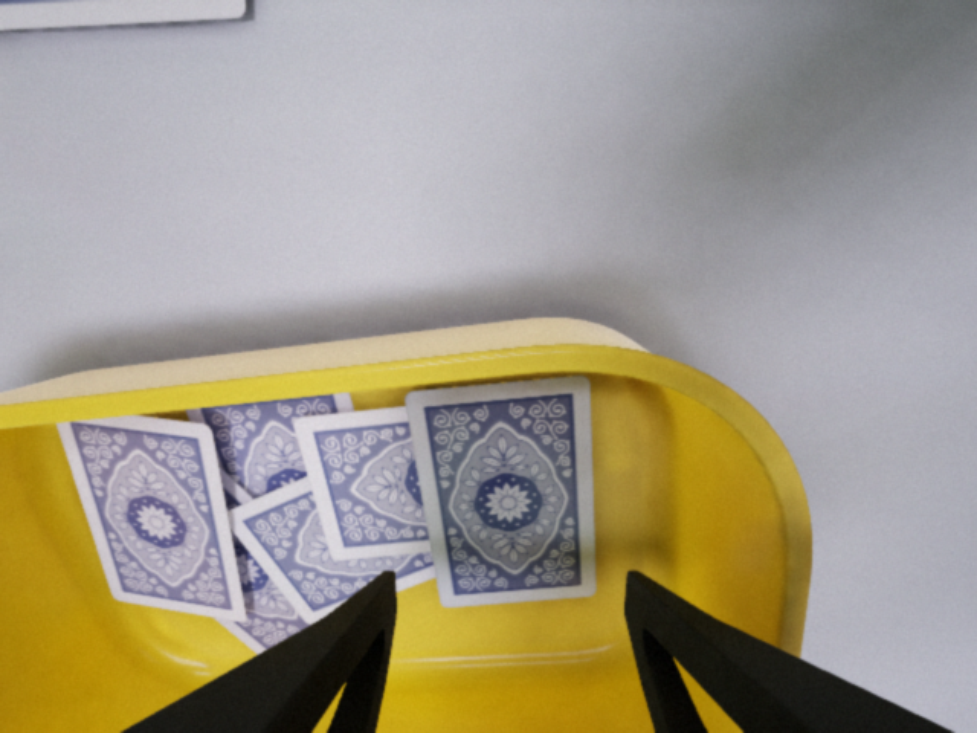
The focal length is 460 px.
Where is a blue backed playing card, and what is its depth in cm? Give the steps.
Position in the image: (525, 494)
Edge pixels: (423, 500), (593, 485)
Size in the image = √((593 − 423)² + (500 − 485)²) = 171 px
Real size ≈ 5.7 cm
Distance from the camera = focal length × real size ÷ size in the image = 460 × 5.7 ÷ 171 = 15.3 cm
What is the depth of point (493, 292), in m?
0.14
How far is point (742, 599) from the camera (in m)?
0.12
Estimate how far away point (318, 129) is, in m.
0.13
